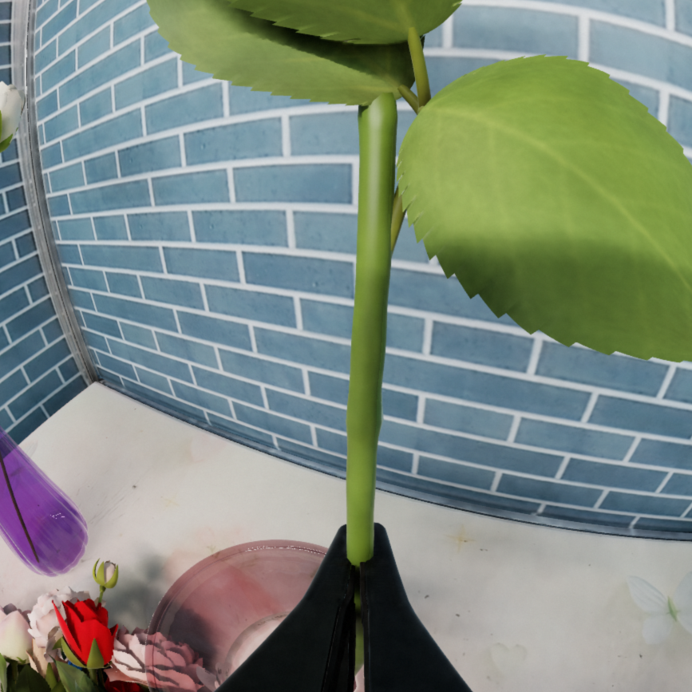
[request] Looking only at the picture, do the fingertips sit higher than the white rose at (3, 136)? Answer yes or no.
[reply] No.
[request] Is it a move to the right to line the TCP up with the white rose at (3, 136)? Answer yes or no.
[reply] No.
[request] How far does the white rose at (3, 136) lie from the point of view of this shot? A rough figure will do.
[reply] Its depth is about 16cm.
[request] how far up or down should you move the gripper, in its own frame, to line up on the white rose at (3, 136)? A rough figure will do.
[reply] About 17cm up.
